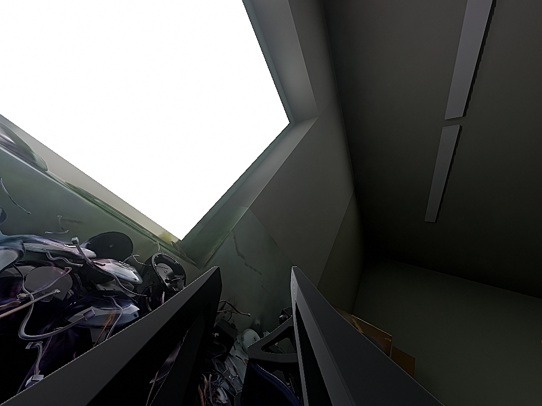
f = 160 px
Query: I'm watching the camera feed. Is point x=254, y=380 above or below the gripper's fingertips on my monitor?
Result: below
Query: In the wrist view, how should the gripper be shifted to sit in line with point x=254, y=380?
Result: left by 11 millimeters and down by 188 millimeters
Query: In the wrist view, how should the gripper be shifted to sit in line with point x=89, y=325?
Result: left by 240 millimeters and down by 169 millimeters
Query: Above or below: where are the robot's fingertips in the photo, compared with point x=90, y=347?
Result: above
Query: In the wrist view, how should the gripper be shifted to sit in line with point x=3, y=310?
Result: left by 306 millimeters and down by 120 millimeters
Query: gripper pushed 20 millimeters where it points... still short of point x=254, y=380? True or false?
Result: true
